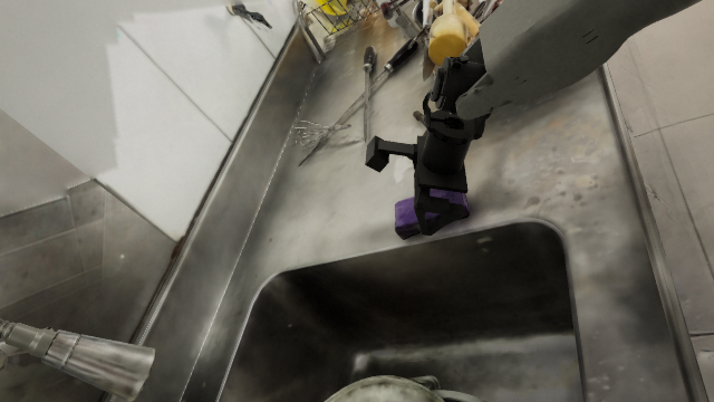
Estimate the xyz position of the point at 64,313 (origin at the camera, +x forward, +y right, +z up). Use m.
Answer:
(0.671, -0.416, -0.159)

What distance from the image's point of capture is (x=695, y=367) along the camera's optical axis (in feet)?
1.362

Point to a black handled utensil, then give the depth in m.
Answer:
(393,64), 1.100 m

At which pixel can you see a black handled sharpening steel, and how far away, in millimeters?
(368, 50), 1202 millimeters

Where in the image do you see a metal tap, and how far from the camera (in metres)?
(59, 348), 0.376 metres

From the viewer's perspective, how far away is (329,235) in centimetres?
84.0

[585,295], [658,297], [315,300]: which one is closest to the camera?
[658,297]

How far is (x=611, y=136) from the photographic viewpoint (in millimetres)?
640

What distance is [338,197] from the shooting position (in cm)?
90.2

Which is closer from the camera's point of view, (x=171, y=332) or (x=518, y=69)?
(x=518, y=69)

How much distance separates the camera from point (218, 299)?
886 mm

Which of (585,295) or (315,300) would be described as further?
(315,300)

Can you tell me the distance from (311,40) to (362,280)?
840 mm

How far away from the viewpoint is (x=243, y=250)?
0.963m

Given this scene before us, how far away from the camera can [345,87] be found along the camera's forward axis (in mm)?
1204

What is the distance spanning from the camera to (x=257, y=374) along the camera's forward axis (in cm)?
80.0

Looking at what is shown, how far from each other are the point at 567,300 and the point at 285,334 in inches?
19.39

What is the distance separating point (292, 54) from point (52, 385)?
0.964 meters

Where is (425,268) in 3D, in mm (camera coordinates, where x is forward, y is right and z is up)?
(753, 109, -108)

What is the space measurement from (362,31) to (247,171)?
2.017 feet
